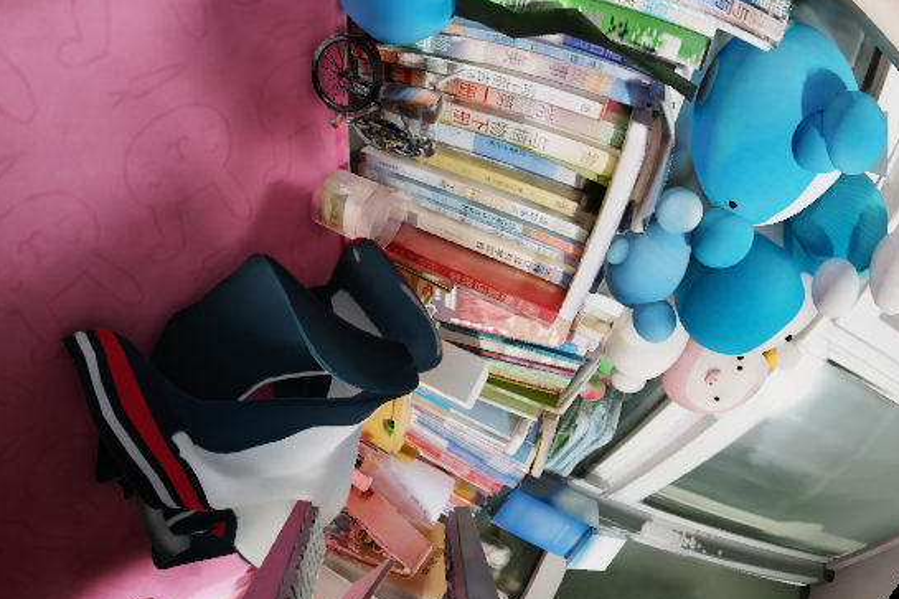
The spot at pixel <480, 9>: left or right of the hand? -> Right
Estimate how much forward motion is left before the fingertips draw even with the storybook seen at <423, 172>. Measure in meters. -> 0.262 meters
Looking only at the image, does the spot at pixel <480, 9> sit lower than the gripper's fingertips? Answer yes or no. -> No
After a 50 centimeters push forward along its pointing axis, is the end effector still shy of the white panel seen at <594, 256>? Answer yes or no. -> No
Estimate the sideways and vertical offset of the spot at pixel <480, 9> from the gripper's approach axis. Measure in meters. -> Right 0.049 meters, then up 0.227 meters
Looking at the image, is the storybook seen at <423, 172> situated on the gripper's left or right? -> Right
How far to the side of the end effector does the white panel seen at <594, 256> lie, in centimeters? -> Right 15.0 centimeters
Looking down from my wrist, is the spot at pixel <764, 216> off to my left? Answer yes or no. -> No
